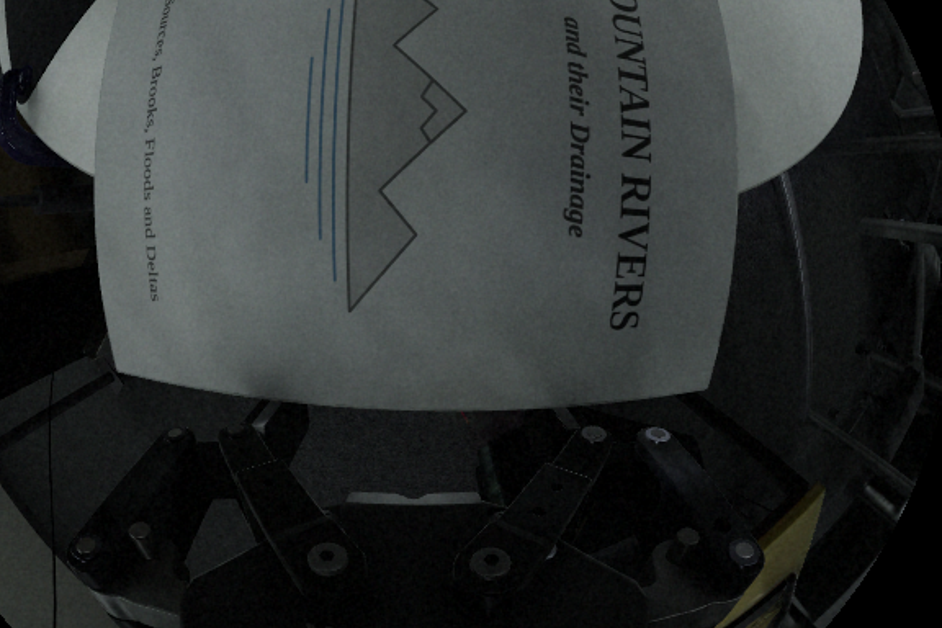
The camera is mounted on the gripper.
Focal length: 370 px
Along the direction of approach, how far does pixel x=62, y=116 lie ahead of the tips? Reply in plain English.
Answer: Approx. 49 mm.
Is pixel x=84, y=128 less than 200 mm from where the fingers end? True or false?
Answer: False.
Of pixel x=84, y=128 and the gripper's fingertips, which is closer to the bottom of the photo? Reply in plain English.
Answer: The gripper's fingertips are closer to the bottom edge than pixel x=84, y=128.
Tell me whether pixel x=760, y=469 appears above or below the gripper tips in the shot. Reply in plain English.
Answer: Pixel x=760, y=469 appears below the gripper tips in the shot.
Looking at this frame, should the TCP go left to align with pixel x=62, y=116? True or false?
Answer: True.
